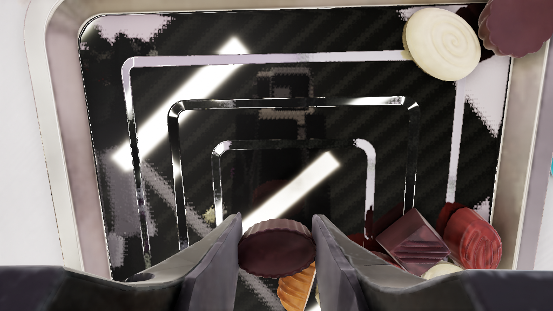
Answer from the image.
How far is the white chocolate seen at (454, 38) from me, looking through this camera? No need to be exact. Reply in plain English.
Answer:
It's roughly 14cm from the lens.
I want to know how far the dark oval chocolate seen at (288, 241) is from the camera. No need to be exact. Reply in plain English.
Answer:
14cm.
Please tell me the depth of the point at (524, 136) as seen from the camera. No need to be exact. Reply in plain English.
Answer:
Roughly 15cm from the viewpoint.
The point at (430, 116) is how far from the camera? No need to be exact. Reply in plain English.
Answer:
Depth: 16cm.
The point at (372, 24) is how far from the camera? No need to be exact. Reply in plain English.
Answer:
Roughly 15cm.
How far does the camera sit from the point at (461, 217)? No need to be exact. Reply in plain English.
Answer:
About 16cm.
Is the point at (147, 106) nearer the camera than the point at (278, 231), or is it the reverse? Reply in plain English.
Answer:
The point at (278, 231) sits closer.
